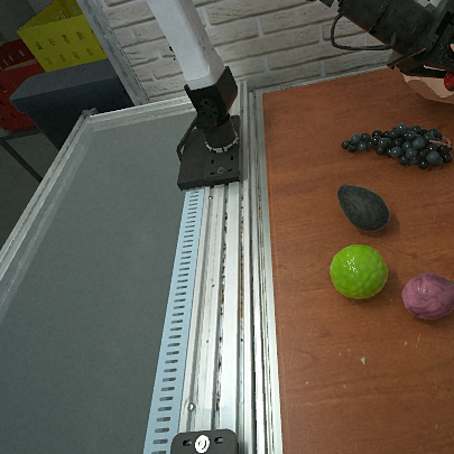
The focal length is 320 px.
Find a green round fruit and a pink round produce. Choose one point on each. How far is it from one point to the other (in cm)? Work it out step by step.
Green round fruit: pixel (370, 269), depth ≈ 38.2 cm
Pink round produce: pixel (429, 305), depth ≈ 36.3 cm
Difference across the image ≈ 7.3 cm
Depth difference = 38.2 - 36.3 = 1.9 cm
Straight-line distance = √(difference across the image² + depth difference²) = √(7.3² + 1.9²) = 7.5 cm
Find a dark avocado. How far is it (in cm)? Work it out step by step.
Pixel: (376, 211)
Edges: (341, 186), (383, 227)
Apparent size = √((383 - 341)² + (227 - 186)²) = 59 px
Actual size ≈ 8.8 cm
Distance from the camera = focal length × actual size / apparent size = 320 × 8.8 / 59 = 47.7 cm
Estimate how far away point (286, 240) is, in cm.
51.4
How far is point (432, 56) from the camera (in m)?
0.394
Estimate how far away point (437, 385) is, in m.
0.352
